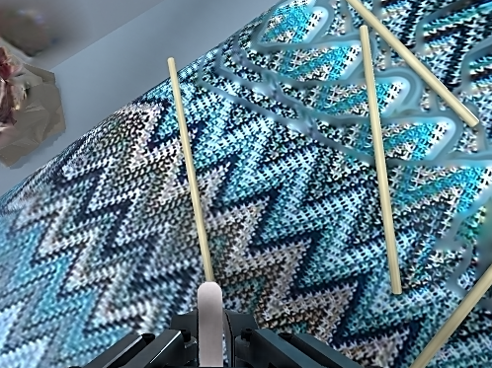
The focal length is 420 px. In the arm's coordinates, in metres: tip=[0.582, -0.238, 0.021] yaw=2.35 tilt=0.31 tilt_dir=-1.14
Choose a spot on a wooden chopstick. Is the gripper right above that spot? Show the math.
Wooden chopstick: pixel (443, 331)
Going straight down, the gripper lands at: (247, 282)
Error right in the image ≈ 0.129 m
Error up in the image ≈ -0.026 m
Image right, in the arm's axes = (cos(yaw), sin(yaw)) = (cos(2.35), sin(2.35)) = (-0.703, 0.711)
Image up, in the arm's axes = (-sin(yaw), cos(yaw)) = (-0.711, -0.703)
Move = error right × image right + error up × image up = 0.129 × (-0.703, 0.711) + (-0.026) × (-0.711, -0.703) = (-0.072, 0.110) m
Target = tip + move = (0.582, -0.238) + (-0.072, 0.110) = (0.510, -0.128) m
Length of the move = √((-0.072)² + 0.110²) = 0.131 m
Lined up (within 0.02 m)? 0.131 ≥ 0.02, so no
